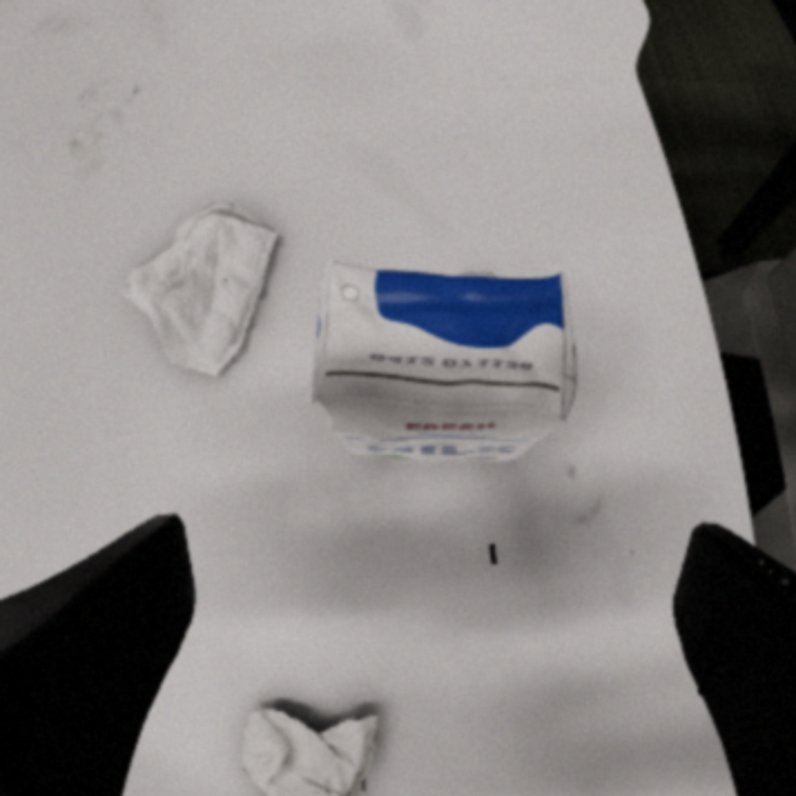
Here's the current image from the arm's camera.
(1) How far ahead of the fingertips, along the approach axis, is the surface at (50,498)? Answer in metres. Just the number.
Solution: 0.120
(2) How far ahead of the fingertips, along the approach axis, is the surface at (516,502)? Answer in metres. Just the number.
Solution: 0.129
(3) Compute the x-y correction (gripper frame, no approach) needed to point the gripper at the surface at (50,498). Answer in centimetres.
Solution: 17.5 left / 6.7 down
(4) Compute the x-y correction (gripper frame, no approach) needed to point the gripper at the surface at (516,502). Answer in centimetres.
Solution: 3.2 right / 6.3 down
